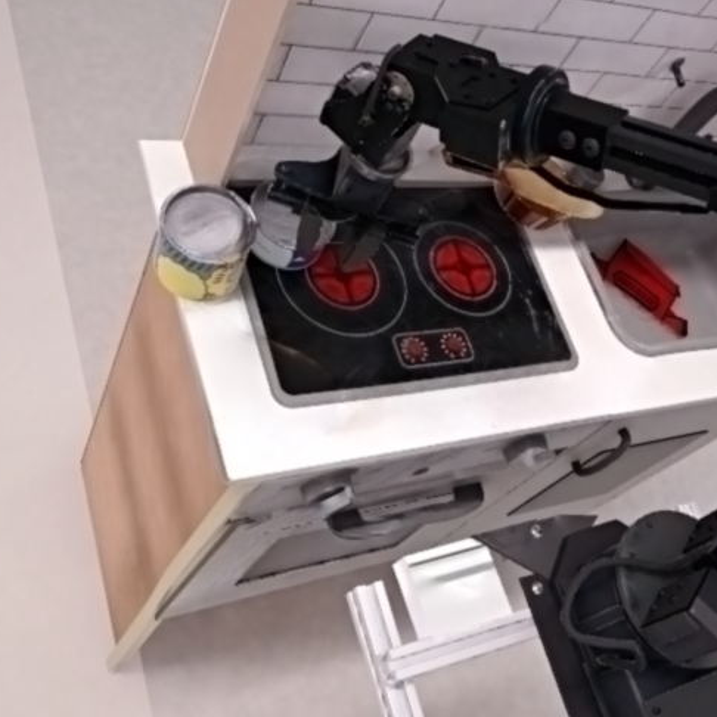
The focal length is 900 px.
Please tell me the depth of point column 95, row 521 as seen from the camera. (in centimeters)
About 121.2 centimeters

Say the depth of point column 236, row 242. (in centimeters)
About 62.5 centimeters

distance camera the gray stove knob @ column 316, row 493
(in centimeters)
About 67.3 centimeters

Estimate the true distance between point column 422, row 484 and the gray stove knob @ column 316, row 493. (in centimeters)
About 14.5 centimeters

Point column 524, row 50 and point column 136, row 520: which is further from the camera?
Point column 136, row 520

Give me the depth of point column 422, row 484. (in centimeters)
About 78.8 centimeters

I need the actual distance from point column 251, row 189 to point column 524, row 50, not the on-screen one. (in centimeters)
About 24.8 centimeters

